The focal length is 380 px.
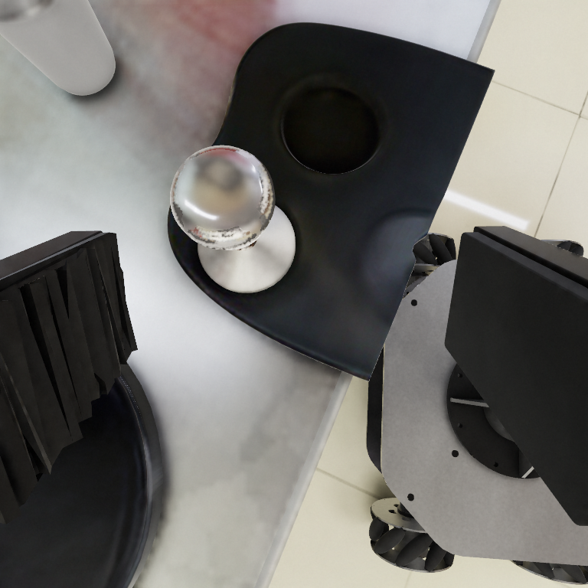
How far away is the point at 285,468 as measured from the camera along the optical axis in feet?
0.718

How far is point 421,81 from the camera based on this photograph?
241 mm

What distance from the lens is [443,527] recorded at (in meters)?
0.665

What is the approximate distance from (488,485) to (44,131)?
79.2 cm

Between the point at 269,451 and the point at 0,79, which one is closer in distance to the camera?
the point at 269,451

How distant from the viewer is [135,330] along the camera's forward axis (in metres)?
0.232

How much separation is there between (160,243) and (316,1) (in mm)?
197

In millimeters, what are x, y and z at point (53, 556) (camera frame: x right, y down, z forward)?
(-132, 144, 211)

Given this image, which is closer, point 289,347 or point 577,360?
point 577,360

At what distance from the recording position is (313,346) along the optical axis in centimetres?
21.8

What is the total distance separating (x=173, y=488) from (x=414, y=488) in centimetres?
58.3

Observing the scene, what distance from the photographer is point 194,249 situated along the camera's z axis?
231 millimetres

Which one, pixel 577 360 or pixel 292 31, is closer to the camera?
pixel 577 360

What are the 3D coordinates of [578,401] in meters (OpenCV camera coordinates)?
(0.035, 0.013, 0.047)

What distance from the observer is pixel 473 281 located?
74 millimetres

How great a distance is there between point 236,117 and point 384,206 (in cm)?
10.7

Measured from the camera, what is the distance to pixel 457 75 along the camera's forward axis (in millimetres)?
241
